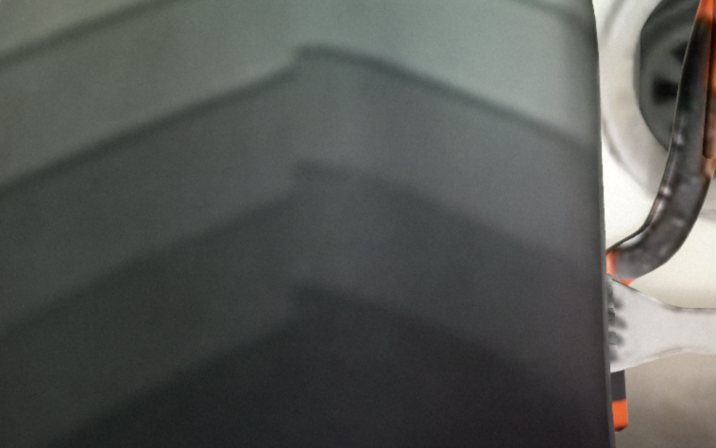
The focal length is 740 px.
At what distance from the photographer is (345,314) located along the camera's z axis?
9.2cm

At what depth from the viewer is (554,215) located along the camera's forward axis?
9.5 cm

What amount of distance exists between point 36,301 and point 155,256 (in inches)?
0.62

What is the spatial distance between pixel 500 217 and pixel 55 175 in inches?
2.30

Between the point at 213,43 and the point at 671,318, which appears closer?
the point at 213,43

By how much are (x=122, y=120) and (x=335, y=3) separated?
0.109 ft

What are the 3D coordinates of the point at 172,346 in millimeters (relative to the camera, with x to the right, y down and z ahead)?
(-23, 15, 91)

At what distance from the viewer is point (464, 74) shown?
0.100m

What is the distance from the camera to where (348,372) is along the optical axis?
0.090 meters

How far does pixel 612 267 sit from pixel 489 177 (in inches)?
6.62

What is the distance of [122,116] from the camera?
0.099 meters

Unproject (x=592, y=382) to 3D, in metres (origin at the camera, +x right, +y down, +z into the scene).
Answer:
(0.028, 0.019, 0.088)

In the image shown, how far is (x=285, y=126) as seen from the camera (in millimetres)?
98

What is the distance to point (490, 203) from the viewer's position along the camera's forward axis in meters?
0.096

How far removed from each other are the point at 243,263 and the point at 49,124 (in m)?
0.033

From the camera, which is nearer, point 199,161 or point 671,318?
point 199,161

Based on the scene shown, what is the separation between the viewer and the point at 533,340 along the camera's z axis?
90mm

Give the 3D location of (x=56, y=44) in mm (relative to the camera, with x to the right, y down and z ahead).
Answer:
(-41, -25, 101)

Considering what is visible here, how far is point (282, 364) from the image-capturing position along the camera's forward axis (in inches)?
3.57
